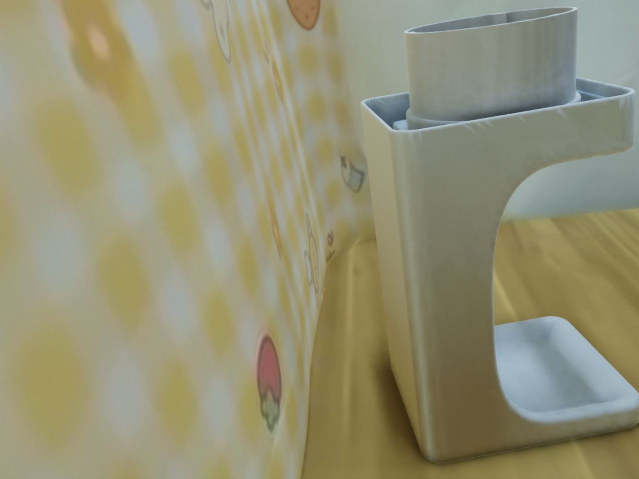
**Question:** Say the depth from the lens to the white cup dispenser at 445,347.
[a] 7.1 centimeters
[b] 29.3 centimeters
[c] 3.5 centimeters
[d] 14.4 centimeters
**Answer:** [b]

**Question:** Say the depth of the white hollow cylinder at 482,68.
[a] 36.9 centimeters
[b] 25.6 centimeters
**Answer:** [b]

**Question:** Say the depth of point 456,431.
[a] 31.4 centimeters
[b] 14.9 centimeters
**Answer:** [a]

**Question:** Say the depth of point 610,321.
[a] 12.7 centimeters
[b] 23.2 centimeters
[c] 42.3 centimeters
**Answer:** [c]

